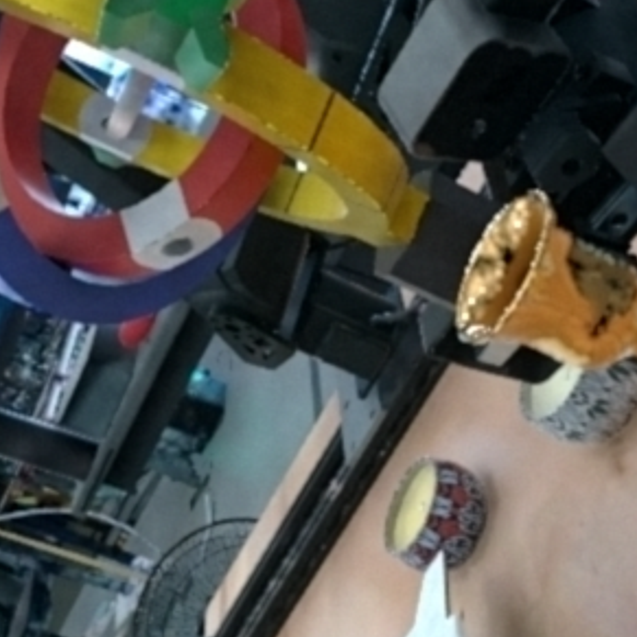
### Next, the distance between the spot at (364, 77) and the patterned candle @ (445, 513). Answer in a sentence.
In the real scene, the spot at (364, 77) and the patterned candle @ (445, 513) are separated by 23.4 cm, point to point.

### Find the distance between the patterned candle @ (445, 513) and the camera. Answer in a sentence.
The camera sees the patterned candle @ (445, 513) at a depth of 53.7 cm.

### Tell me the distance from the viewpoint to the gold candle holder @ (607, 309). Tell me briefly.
The depth of the gold candle holder @ (607, 309) is 20.1 cm.

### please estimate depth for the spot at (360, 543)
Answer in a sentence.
The photo places the spot at (360, 543) at a depth of 71.0 cm.

